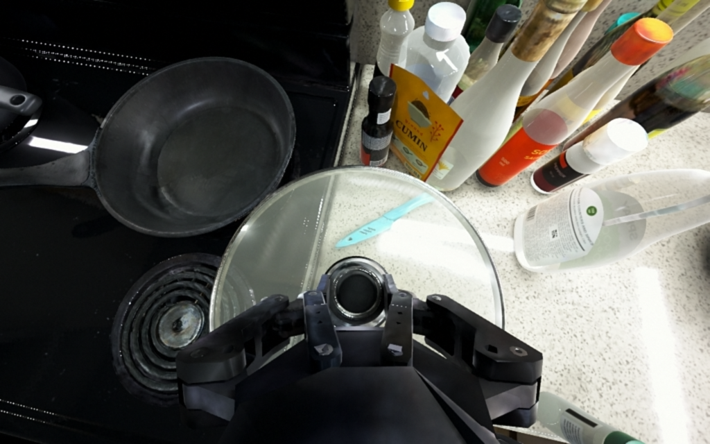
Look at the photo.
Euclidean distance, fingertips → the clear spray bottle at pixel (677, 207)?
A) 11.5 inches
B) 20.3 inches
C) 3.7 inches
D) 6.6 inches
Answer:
A
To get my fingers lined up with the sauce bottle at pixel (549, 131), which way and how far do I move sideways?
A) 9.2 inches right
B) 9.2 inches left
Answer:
A
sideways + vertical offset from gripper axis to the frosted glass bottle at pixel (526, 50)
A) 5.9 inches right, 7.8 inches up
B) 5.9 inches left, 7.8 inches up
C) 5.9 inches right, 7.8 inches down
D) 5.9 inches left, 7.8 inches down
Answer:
A
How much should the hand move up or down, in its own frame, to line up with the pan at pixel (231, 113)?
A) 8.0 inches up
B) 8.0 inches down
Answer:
A
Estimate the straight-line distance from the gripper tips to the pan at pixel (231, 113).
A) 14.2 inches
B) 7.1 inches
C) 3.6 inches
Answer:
A
